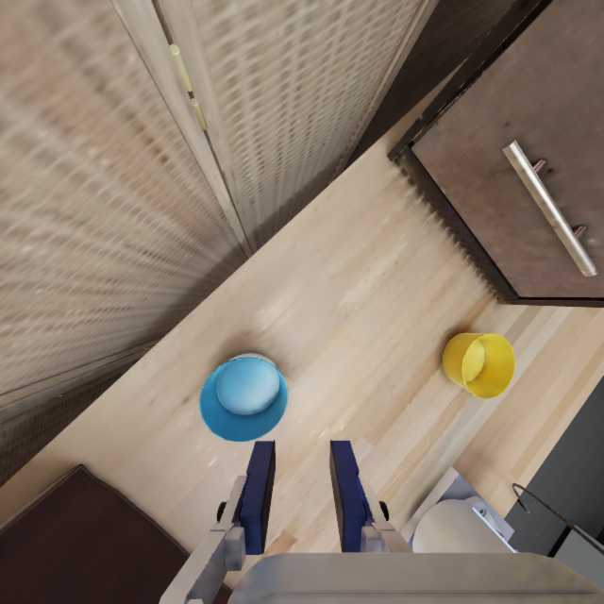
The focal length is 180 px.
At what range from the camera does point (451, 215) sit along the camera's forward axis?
31.7 centimetres

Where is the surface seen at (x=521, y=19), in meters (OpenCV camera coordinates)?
(0.193, -0.248, 0.157)

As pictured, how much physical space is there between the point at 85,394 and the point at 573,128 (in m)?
1.344

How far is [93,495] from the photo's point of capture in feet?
0.785

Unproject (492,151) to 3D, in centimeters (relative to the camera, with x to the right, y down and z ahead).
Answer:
(24.0, -19.0, 22.6)

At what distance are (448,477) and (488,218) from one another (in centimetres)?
48.1

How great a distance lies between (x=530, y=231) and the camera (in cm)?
25.5

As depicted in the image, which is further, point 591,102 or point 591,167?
point 591,167

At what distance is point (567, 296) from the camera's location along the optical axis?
0.920 ft

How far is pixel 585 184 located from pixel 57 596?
68.5 cm

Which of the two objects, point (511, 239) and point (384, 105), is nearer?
point (511, 239)

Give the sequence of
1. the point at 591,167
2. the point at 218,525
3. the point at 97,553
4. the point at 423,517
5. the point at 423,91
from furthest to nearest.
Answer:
the point at 423,91 > the point at 423,517 > the point at 97,553 > the point at 591,167 > the point at 218,525

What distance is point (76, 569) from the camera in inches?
7.56

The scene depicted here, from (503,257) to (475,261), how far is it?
4.3cm

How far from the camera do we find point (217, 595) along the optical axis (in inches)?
10.70

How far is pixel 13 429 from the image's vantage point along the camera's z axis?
50.6 cm

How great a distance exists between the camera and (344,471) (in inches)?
3.54

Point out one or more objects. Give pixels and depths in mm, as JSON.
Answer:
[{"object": "blue bowl", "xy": [232, 409], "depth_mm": 282}, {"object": "yellow bowl", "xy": [494, 372], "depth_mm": 346}]
